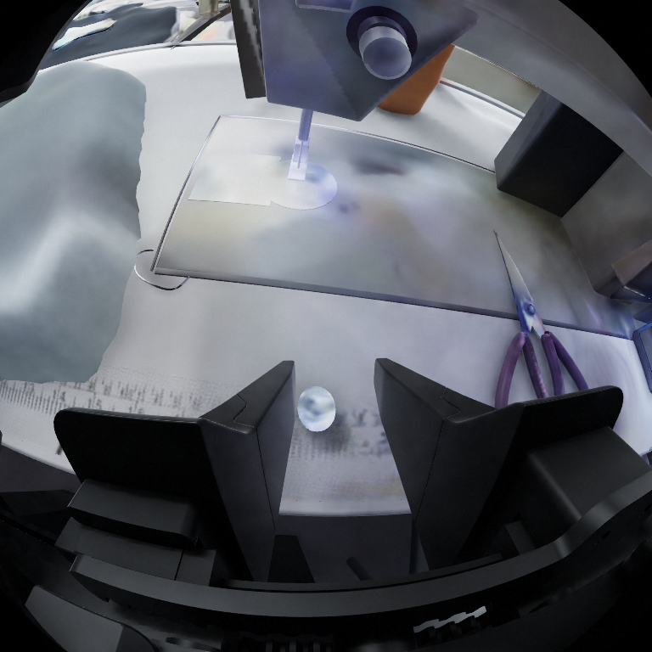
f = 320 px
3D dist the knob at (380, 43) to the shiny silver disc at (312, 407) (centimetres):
14.3
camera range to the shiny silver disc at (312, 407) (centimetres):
14.0
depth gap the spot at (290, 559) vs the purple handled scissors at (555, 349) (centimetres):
32.2
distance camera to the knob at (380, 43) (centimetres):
6.6
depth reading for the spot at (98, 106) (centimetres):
14.9
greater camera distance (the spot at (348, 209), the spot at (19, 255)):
spot at (348, 209)
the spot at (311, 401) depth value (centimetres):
14.2
